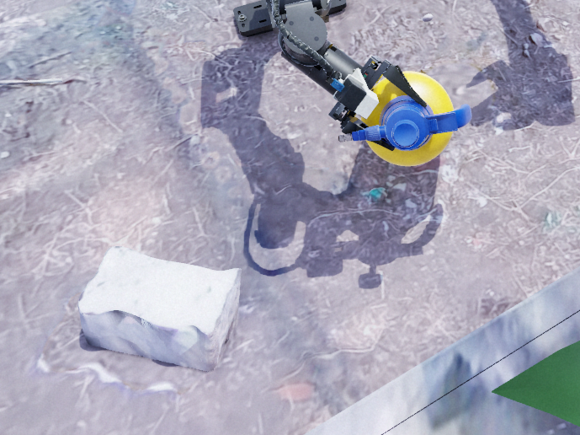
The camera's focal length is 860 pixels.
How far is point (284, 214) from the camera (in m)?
1.34
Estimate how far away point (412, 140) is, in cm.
110.0
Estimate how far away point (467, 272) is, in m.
1.26
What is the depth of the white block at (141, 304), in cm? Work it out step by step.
True size ≈ 22.0 cm
Endpoints: (81, 293), (236, 322)
Size in the image = √((236 − 81)² + (322 − 293)²) = 158 px
Distance from the camera = focal length × true size ÷ size in the image = 860 × 22.0 ÷ 158 = 119.7 cm
